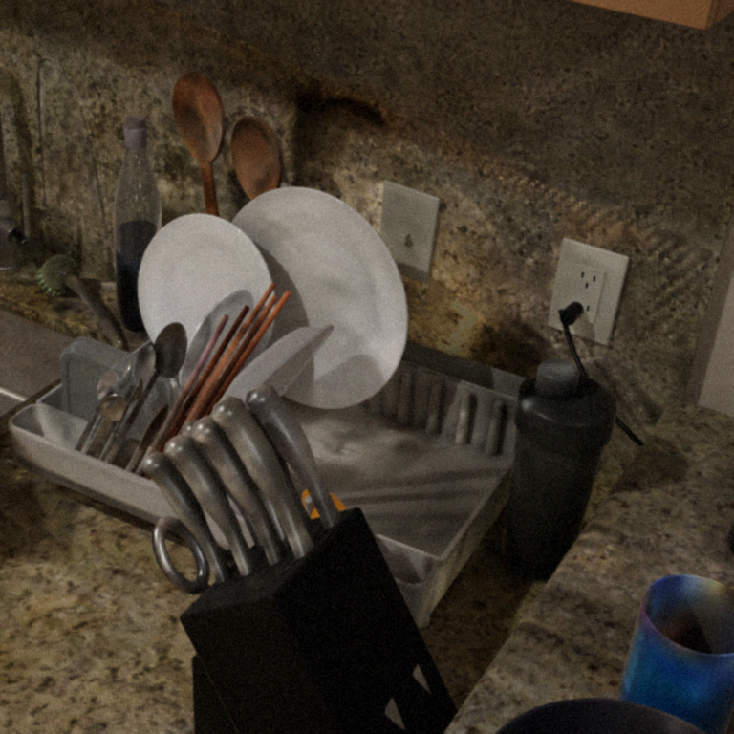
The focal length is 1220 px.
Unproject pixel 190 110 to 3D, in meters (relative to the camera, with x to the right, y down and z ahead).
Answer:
(-0.207, -0.301, 1.427)

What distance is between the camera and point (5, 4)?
5.198ft

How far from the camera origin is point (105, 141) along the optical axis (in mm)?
1601

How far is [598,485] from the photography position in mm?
1392

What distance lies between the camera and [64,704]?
105.8 cm

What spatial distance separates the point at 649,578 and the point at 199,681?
1.334 feet

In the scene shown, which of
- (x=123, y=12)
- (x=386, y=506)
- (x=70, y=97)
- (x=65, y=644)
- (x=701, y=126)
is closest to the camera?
(x=65, y=644)

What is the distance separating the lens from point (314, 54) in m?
1.383

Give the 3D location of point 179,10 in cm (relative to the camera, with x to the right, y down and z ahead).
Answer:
(-22.4, -42.5, 145.1)

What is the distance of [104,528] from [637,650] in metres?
0.595

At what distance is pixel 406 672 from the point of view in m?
0.973

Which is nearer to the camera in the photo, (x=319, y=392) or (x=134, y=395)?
(x=134, y=395)

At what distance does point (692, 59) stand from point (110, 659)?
788 millimetres

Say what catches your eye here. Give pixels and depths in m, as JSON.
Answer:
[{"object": "wooden spoon", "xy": [263, 151], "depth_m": 1.386}, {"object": "black shaker", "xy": [557, 449], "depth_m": 1.141}, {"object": "utensils", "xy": [170, 341], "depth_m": 1.159}]

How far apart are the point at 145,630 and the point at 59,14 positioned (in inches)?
32.45

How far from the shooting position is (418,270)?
56.46 inches

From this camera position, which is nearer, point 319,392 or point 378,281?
point 378,281

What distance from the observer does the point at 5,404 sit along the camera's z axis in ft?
5.596
